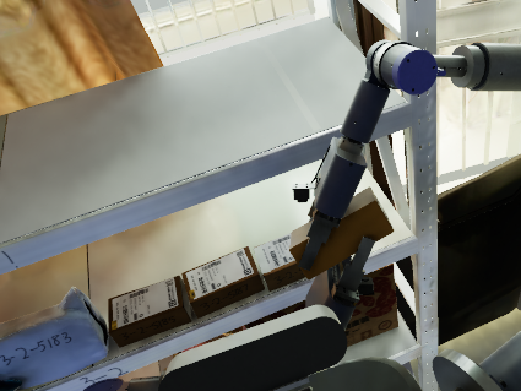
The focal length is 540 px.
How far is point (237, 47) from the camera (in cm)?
116.9
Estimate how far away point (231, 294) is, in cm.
108.8
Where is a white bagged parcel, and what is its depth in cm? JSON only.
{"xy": [43, 334], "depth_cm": 97.4}
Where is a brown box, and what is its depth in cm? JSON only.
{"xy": [137, 319], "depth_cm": 104.2}
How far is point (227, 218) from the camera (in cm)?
129.4
